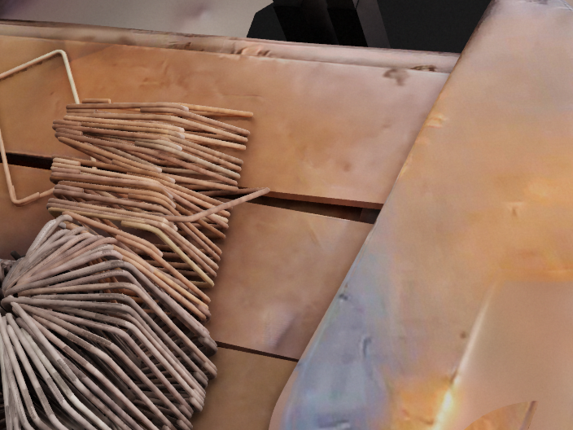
Along the viewing direction, how far away is point (277, 358)?

Roughly 1021 millimetres.

Say whether point (216, 256) sits closer to the lens than point (186, 70) does. Yes or no?

Yes.

How far is point (566, 182) from me, looking through this camera?

Roughly 1019 millimetres.

From this vantage point, how far off is point (222, 234)?

Roughly 1088 millimetres.

Measure the straight-line distance from point (186, 70) to point (337, 172).

Roughly 238 millimetres.

Estimate the distance from the camera to point (337, 172).

Roughly 1113 millimetres.

